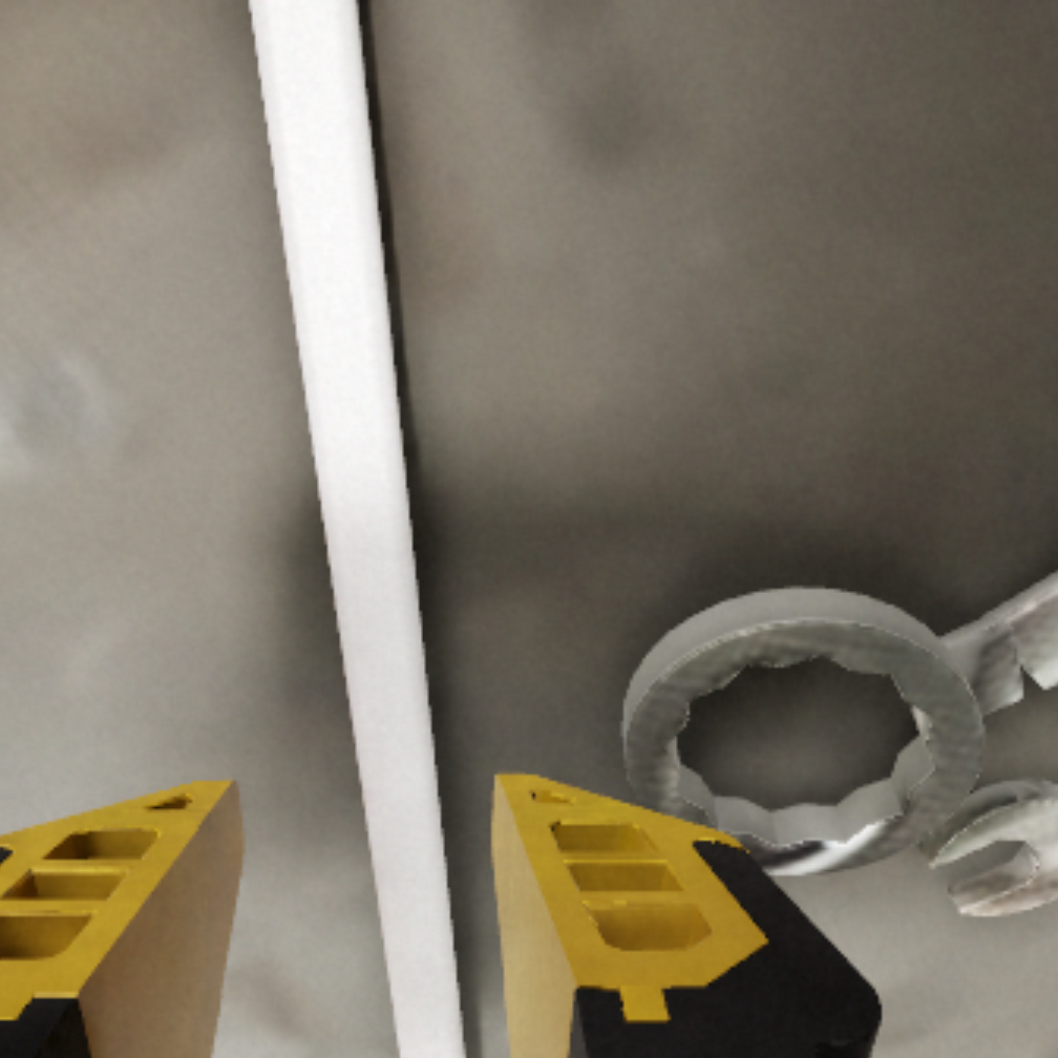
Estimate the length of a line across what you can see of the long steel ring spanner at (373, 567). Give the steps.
Physical size ~ 1.5 cm
Edge pixels: (331, 574), (415, 562)
Apparent size = sqrt((415 - 331)**2 + (574 - 562)**2) = 85 px
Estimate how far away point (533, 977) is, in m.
0.114
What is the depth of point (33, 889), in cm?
11.5
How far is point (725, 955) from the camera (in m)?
0.094
